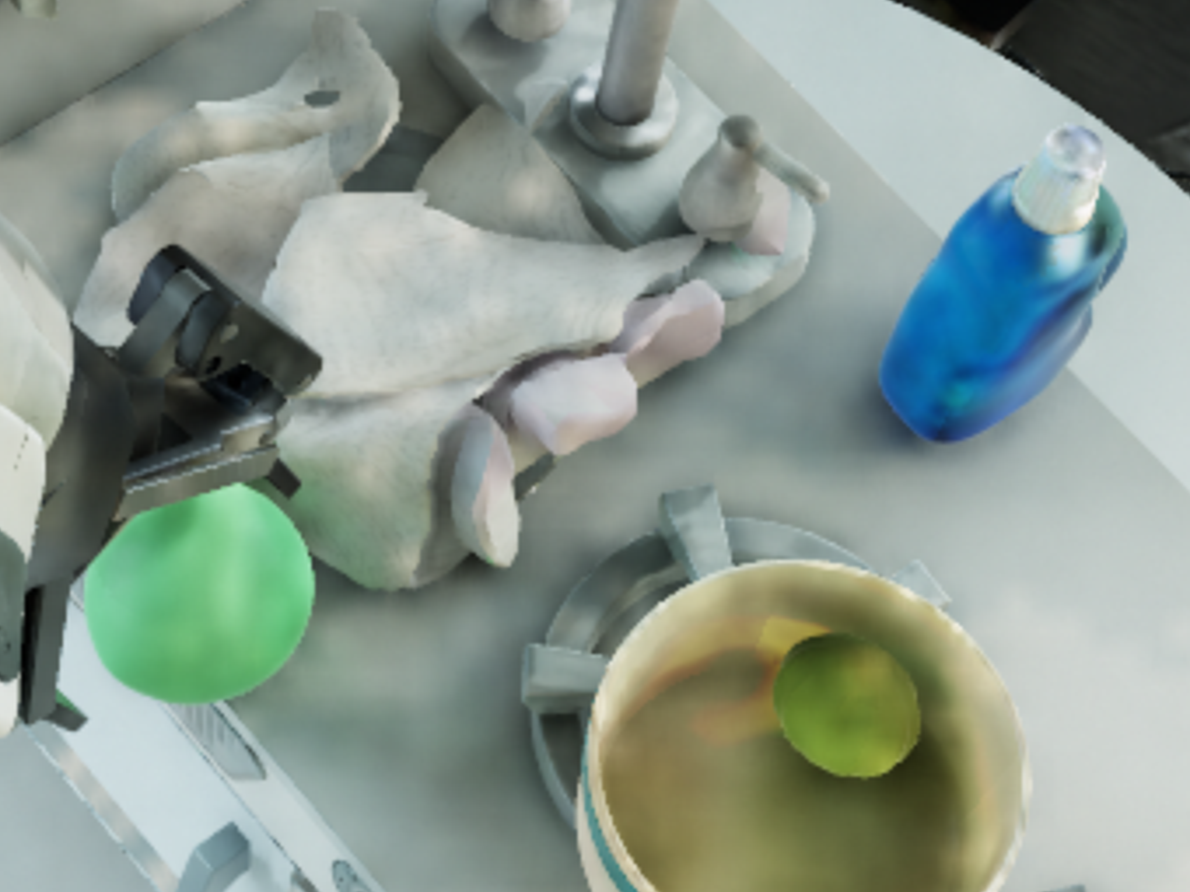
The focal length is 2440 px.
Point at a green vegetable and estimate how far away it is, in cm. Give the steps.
Location: (841, 690)
Endpoints: (773, 704), (917, 704)
Span in pixels = 917 - 773 = 144 px
Physical span ≈ 4.2 cm
Depth = focal length × physical span / span in pixels = 2440 × 4.2 / 144 = 71.2 cm
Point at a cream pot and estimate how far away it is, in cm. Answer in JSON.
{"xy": [729, 876], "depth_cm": 71.8}
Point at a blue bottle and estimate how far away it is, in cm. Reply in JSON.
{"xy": [1023, 281], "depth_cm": 72.8}
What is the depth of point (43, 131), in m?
0.818
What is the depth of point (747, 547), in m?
0.777
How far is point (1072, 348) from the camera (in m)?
0.792
